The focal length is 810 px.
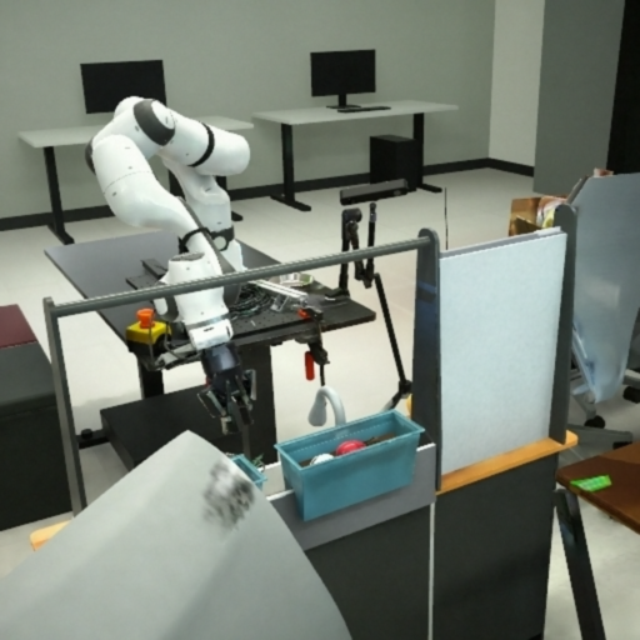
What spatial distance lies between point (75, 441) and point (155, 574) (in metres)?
0.517

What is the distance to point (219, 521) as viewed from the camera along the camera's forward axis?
2.714ft

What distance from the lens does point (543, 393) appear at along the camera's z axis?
68.40 inches

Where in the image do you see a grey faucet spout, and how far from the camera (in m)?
[314,419], 1.610 m

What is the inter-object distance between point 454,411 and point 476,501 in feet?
0.721

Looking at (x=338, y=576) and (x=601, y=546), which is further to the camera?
(x=601, y=546)

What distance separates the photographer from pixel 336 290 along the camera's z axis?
220.9cm

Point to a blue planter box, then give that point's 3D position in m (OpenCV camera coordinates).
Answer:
[323, 479], at (0.005, 0.276, 1.410)

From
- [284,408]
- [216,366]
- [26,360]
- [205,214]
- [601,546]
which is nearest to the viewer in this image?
[216,366]

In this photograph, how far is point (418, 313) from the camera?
1537 mm

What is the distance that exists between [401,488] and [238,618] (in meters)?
0.789

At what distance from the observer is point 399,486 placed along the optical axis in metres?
1.524

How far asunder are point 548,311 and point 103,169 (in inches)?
37.44

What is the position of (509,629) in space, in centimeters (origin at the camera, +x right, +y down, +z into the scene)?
(43.9, 71.7, 188.3)

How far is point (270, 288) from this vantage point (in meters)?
2.124

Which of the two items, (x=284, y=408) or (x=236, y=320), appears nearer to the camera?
(x=236, y=320)

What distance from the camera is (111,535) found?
2.452 feet

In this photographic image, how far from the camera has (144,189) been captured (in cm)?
163.2

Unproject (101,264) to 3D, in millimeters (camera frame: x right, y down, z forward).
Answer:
(-693, -177, 2583)
